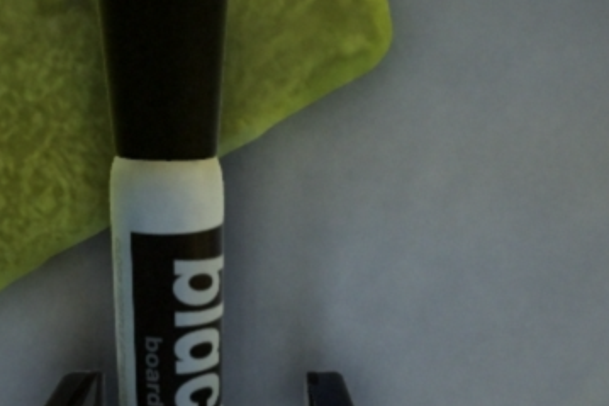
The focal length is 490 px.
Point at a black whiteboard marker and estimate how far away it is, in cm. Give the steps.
Location: (175, 401)
Endpoints: (115, 333), (222, 333)
Size in pixels = 222 − 115 = 107 px
Physical size ≈ 1.7 cm
Depth = focal length × physical size / size in pixels = 490 × 1.7 / 107 = 7.8 cm
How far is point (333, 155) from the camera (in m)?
0.086
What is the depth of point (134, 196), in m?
0.067
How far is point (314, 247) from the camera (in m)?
0.090
